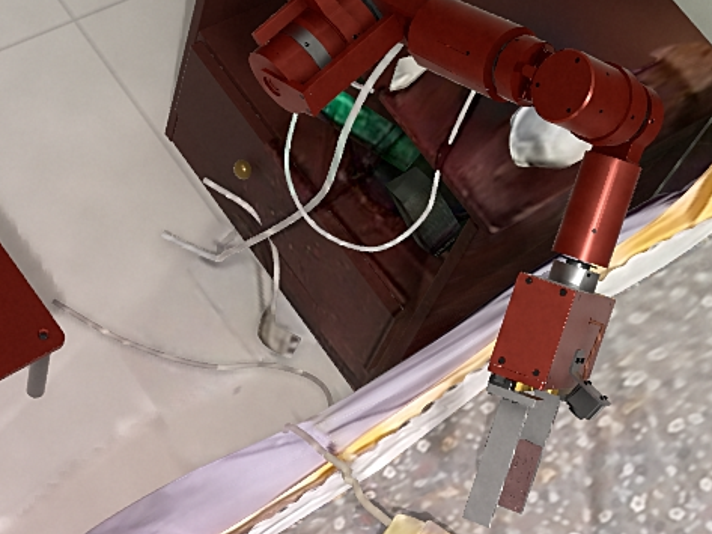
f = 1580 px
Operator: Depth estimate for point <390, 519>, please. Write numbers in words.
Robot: One thousand three hundred thirteen millimetres
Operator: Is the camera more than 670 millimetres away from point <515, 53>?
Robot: Yes
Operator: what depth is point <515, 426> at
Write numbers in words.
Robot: One thousand one hundred twenty-one millimetres
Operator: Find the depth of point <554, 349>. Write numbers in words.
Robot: One thousand ninety millimetres
